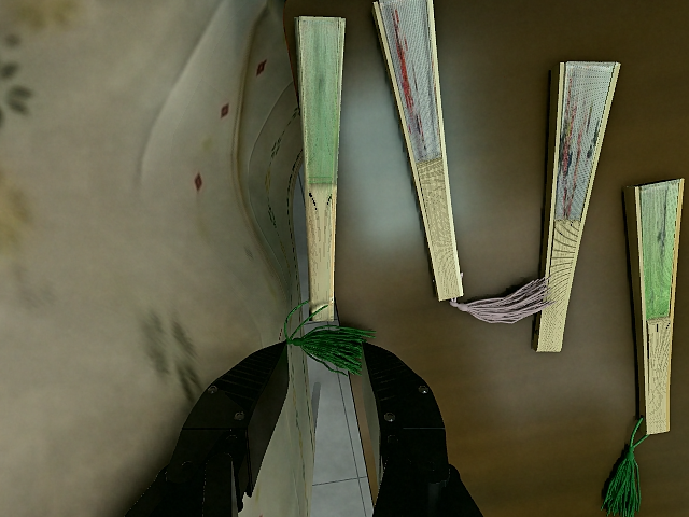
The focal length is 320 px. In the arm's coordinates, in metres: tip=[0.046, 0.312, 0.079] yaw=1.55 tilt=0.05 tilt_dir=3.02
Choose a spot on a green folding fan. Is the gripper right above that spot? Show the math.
Green folding fan: pixel (322, 54)
Going straight down, the gripper lands at: (330, 311)
Offset right in the picture ≈ -0.004 m
Offset up in the picture ≈ 0.179 m
Picture right, in the arm's axes = (cos(yaw), sin(yaw)) = (cos(1.55), sin(1.55)) = (0.021, 1.000)
Picture up, in the arm's axes = (-sin(yaw), cos(yaw)) = (-1.000, 0.021)
Move = offset right * picture right + offset up * picture up = -0.004 * (0.021, 1.000) + 0.179 * (-1.000, 0.021) = (-0.179, 0.000) m
New position = tip + move = (0.046, 0.312) + (-0.179, 0.000) = (-0.133, 0.312) m
Distance to move = sqrt((-0.179)^2 + 0.000^2) = 0.179 m
Lined up (within 0.02 m)? 0.179 >= 0.02, so no
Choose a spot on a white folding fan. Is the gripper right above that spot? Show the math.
White folding fan: pixel (588, 81)
Going straight down, the gripper lands at: (330, 311)
Offset right in the picture ≈ 0.174 m
Offset up in the picture ≈ 0.164 m
Picture right, in the arm's axes = (cos(yaw), sin(yaw)) = (cos(1.55), sin(1.55)) = (0.021, 1.000)
Picture up, in the arm's axes = (-sin(yaw), cos(yaw)) = (-1.000, 0.021)
Move = offset right * picture right + offset up * picture up = 0.174 * (0.021, 1.000) + 0.164 * (-1.000, 0.021) = (-0.160, 0.177) m
New position = tip + move = (0.046, 0.312) + (-0.160, 0.177) = (-0.114, 0.489) m
Distance to move = sqrt((-0.160)^2 + 0.177^2) = 0.239 m
Lined up (within 0.02 m)? 0.239 >= 0.02, so no
